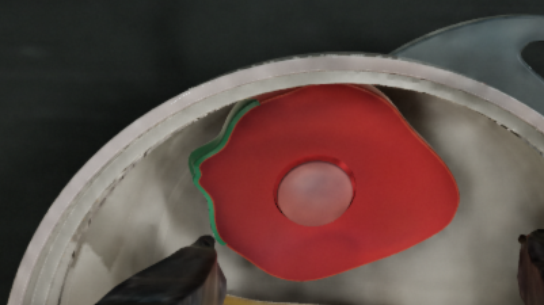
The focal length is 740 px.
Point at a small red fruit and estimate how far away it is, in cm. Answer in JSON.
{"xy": [327, 176], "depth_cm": 14.9}
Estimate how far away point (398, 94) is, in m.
0.17
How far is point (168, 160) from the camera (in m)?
0.17
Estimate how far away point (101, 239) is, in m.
0.15
